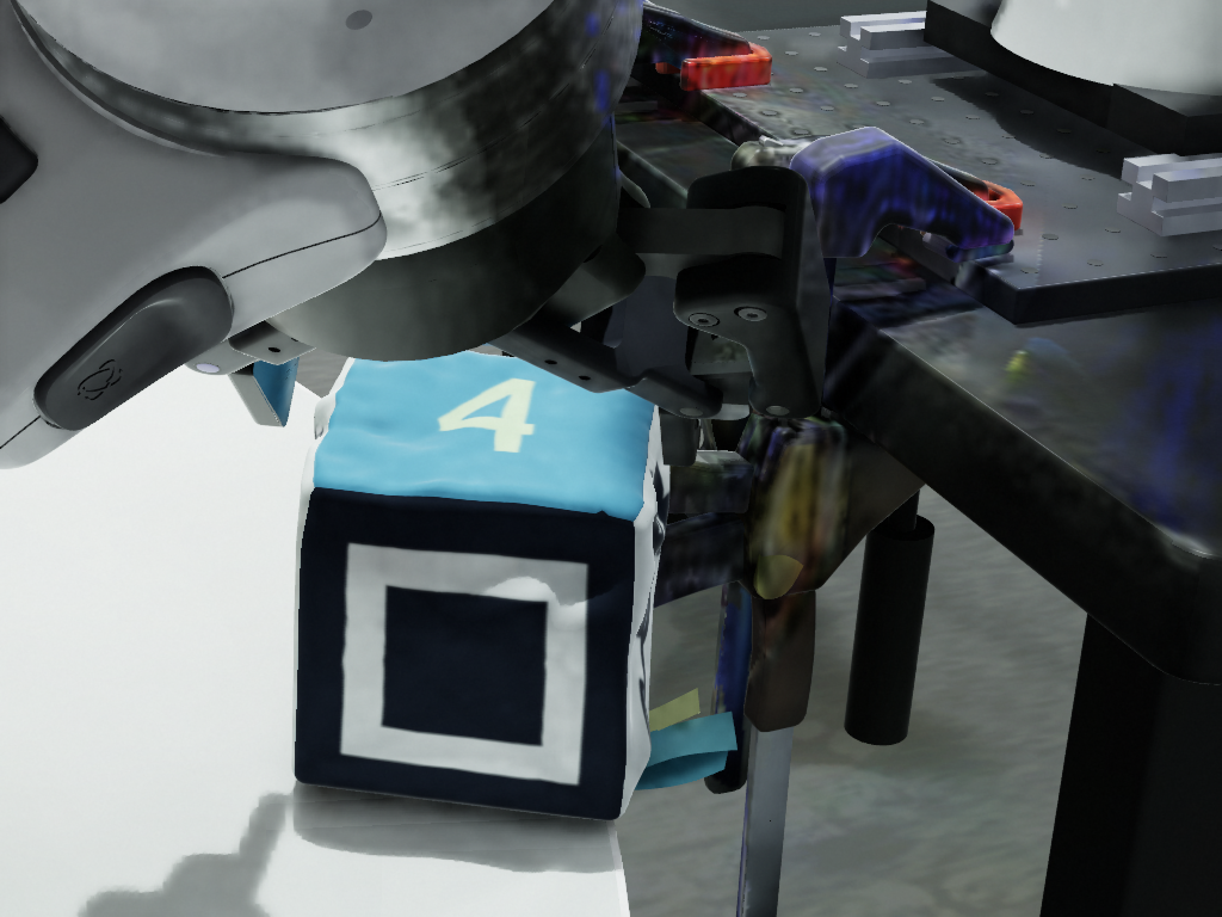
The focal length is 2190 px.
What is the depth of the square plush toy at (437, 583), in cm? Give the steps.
Physical size ≈ 8.1 cm
Edge pixels: (294, 581), (654, 587)
Size in the image = √((654 − 294)² + (587 − 581)²) = 360 px
Depth = focal length × physical size ÷ size in the image = 2190 × 8.1 ÷ 360 = 49.3 cm
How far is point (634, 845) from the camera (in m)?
1.761
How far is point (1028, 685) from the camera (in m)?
2.023
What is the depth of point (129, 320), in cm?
29.2
